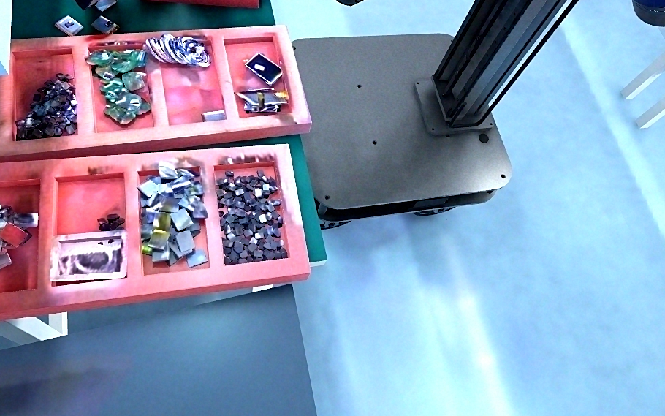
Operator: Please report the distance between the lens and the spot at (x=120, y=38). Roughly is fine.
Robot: 86cm
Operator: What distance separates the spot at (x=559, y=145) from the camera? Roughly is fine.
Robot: 190cm
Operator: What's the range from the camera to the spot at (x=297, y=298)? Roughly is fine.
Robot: 148cm
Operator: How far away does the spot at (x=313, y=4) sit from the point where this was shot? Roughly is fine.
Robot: 197cm
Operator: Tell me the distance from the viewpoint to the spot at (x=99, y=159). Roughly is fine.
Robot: 76cm
